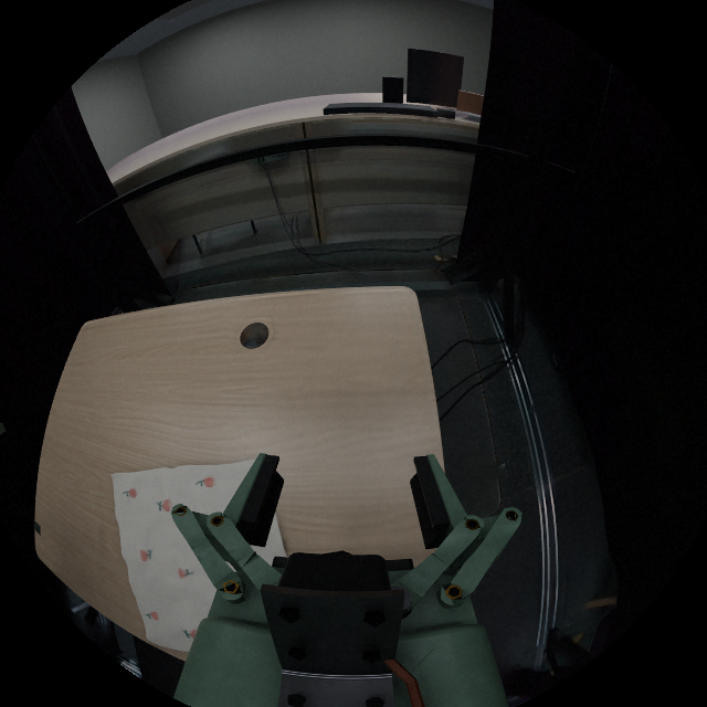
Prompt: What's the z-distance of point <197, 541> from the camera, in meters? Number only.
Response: 0.074

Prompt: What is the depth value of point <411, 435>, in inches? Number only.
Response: 11.9

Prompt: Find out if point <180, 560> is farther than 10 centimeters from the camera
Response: yes

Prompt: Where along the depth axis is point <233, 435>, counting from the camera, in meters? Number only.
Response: 0.307

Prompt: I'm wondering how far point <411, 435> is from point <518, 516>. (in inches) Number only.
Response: 8.6

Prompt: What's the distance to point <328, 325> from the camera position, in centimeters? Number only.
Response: 38.7

